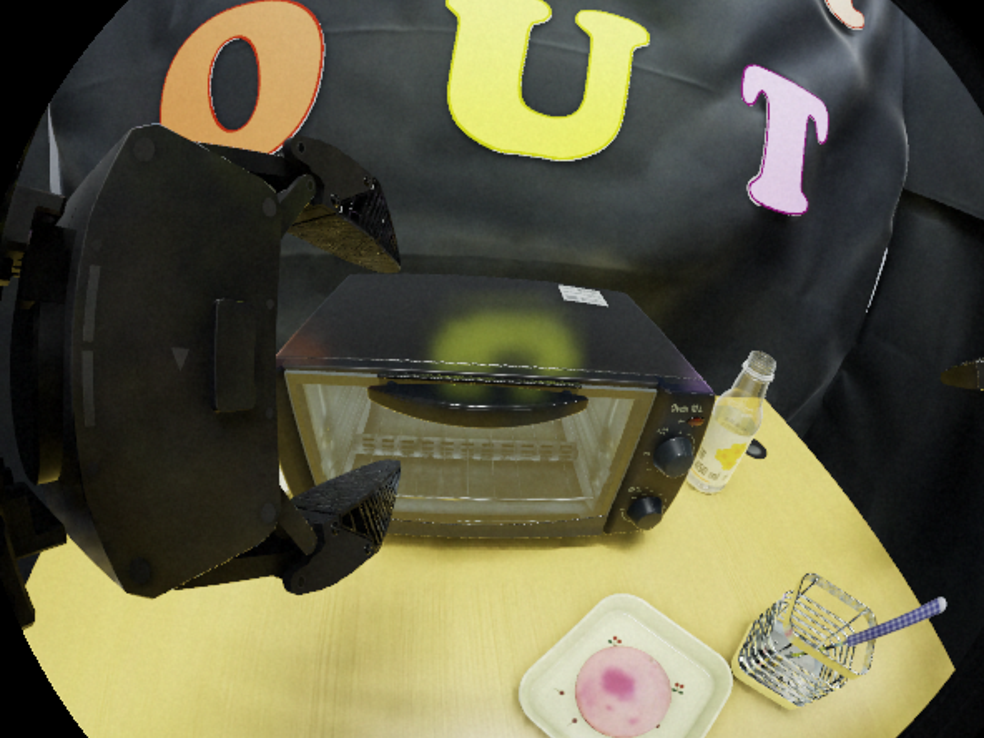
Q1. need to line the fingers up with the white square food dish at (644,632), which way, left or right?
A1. Right, judging by the image.

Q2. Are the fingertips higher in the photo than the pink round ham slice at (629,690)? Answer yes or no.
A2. Yes.

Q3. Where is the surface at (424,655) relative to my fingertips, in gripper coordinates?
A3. In the end effector's own frame, reaching the surface at (424,655) takes a move of 0.029 meters to the left, 0.238 meters down and 0.049 meters forward.

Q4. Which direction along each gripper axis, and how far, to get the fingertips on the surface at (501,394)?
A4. In the end effector's frame, the offset from the fingertips to the surface at (501,394) is 0.043 meters to the right, 0.018 meters down and 0.044 meters forward.

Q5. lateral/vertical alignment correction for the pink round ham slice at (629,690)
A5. You'd go 0.144 meters to the right and 0.267 meters down.

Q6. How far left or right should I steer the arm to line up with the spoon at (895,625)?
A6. Just about 0.370 meters to the right.

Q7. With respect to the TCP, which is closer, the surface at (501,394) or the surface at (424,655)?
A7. Closer one's the surface at (501,394).

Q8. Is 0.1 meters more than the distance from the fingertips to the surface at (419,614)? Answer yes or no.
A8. No

